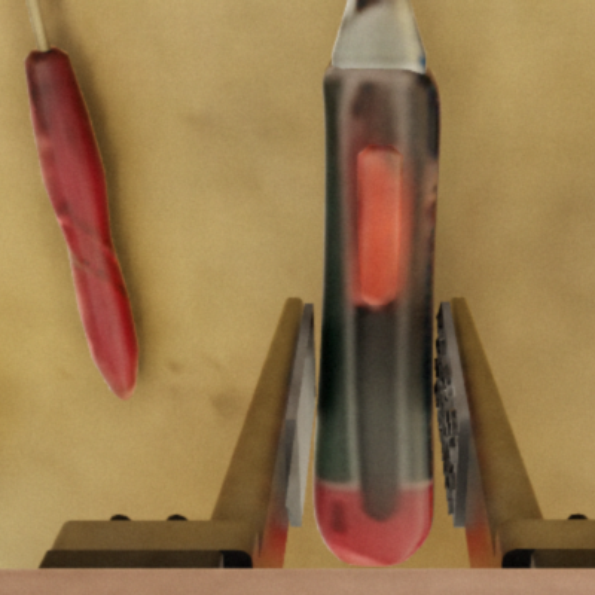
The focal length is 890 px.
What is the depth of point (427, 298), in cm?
18.5
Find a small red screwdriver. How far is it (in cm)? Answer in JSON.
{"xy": [70, 167], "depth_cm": 22.4}
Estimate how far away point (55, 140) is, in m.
0.220
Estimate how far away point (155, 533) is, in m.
0.121
